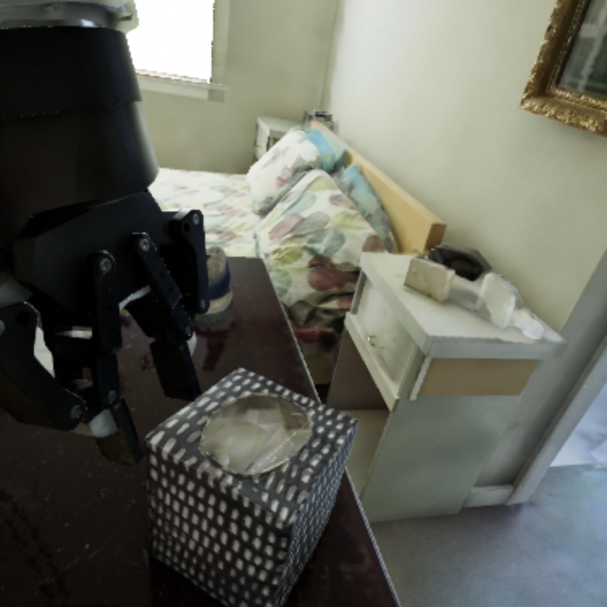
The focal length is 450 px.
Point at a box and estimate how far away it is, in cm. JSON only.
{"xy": [221, 451], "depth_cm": 29.9}
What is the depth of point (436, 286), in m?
1.084
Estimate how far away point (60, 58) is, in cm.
14.1
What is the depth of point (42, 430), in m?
0.452
